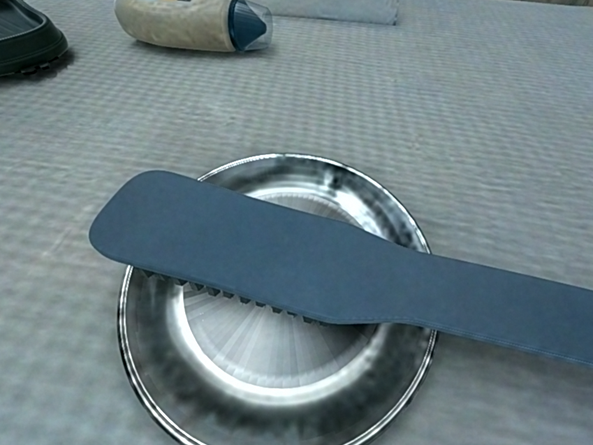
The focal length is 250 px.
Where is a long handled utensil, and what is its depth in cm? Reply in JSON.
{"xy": [404, 289], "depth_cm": 8.8}
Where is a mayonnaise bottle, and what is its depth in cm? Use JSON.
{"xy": [163, 17], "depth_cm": 23.3}
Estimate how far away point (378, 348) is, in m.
0.10
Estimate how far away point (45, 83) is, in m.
0.22
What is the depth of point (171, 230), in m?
0.09
